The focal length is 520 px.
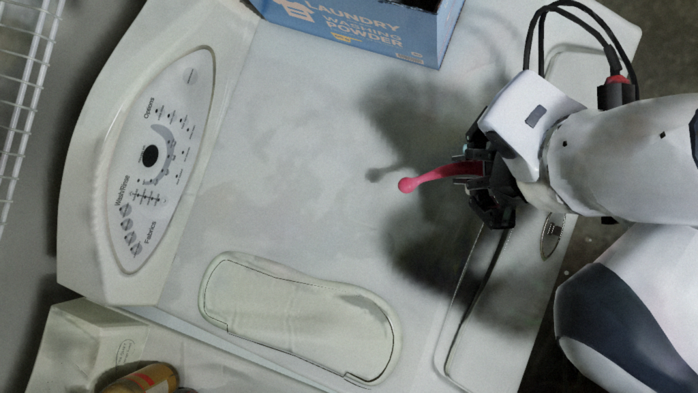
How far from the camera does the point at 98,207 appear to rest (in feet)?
2.321

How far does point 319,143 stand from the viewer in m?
0.799

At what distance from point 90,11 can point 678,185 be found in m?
1.066

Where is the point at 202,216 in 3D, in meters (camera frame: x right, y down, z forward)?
(-0.230, 0.032, 0.826)

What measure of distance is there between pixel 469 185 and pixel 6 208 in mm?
507

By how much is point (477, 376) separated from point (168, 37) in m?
0.662

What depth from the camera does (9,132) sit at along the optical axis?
1.771 ft

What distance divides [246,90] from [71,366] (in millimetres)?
494

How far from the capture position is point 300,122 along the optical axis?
805mm

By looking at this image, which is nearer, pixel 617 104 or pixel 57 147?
pixel 617 104

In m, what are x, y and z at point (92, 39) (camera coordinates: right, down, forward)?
(-0.517, -0.315, 1.055)

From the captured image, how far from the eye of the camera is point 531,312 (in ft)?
2.621

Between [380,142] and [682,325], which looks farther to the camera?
[380,142]

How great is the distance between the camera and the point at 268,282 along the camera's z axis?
79.6cm

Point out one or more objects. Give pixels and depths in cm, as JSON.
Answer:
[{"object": "off-white washer lid", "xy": [356, 352], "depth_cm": 76.8}, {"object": "pink plastic utensil", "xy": [467, 168], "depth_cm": 64.1}]

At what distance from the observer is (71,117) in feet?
3.474

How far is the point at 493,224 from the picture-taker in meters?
0.556

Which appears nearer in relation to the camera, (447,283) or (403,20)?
(403,20)
